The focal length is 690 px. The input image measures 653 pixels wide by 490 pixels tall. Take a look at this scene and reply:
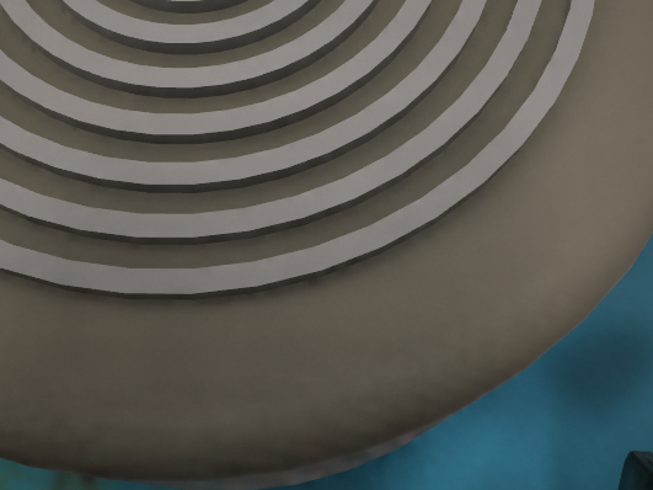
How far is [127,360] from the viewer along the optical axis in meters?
0.062

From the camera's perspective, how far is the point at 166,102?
72mm

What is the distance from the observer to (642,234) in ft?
0.228

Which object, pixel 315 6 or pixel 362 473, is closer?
pixel 315 6

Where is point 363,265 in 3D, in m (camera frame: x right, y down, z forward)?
(0.003, 0.002, 0.066)

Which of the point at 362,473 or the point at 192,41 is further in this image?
the point at 362,473

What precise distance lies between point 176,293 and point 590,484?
8.2 centimetres

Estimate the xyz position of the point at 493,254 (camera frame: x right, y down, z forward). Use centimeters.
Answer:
(1.6, 0.1, 6.7)

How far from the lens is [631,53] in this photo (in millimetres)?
75

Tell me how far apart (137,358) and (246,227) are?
0.016m

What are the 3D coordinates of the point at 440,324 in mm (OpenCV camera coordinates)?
(11, 7, 64)

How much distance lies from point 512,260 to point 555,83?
0.019 meters

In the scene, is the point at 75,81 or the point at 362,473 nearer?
the point at 75,81

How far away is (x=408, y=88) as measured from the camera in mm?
71

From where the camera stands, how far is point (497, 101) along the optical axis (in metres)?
0.073

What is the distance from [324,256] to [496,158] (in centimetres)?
2.0

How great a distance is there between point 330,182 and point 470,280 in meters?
0.017

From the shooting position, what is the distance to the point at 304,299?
6.4cm

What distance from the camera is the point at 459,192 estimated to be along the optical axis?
0.067m

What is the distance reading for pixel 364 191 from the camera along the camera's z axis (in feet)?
0.218

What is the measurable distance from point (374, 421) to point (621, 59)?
0.047 metres
